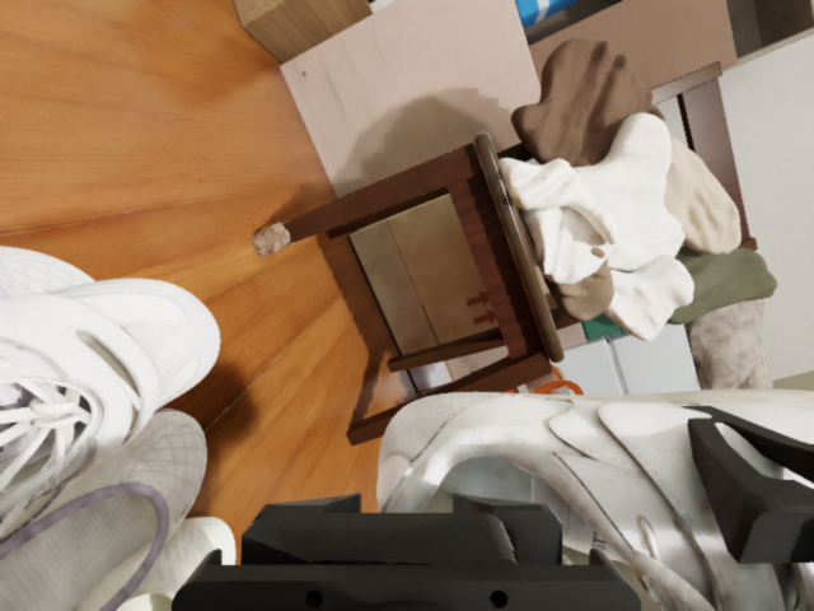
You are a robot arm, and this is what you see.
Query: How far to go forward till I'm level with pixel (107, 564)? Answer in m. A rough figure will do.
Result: 0.14 meters from the fingertips.
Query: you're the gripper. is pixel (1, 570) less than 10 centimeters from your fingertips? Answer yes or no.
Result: No
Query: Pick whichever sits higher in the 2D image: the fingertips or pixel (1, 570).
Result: In the 2D image, the fingertips appear higher than pixel (1, 570).
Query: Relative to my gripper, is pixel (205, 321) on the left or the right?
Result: Looks like left.
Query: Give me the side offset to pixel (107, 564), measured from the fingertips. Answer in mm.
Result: About 237 millimeters left, I think.
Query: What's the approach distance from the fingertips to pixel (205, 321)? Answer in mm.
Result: Close to 127 millimeters.
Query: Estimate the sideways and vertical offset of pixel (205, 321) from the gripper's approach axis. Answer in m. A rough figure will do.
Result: Go 0.15 meters left and 0.08 meters up.
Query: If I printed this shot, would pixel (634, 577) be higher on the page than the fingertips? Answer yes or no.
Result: No.
